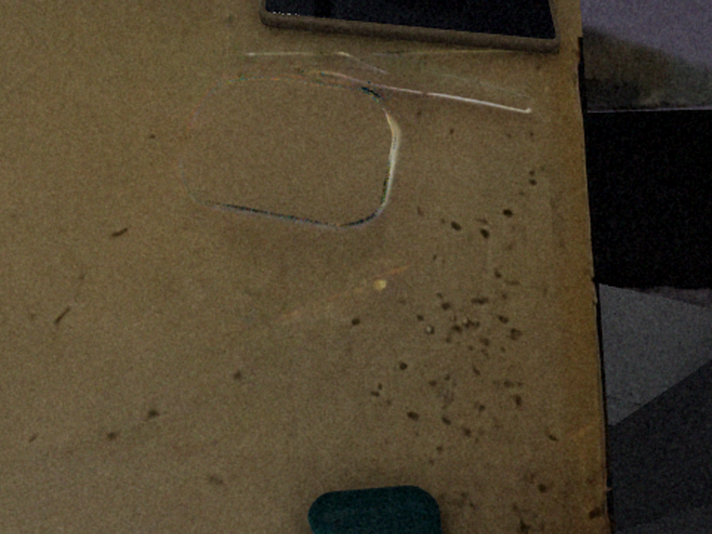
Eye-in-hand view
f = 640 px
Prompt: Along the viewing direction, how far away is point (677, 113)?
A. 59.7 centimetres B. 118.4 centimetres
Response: B. 118.4 centimetres

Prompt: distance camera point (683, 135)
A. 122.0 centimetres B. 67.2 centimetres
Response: A. 122.0 centimetres

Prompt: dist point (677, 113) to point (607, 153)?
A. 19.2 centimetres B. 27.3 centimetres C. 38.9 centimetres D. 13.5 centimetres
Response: D. 13.5 centimetres

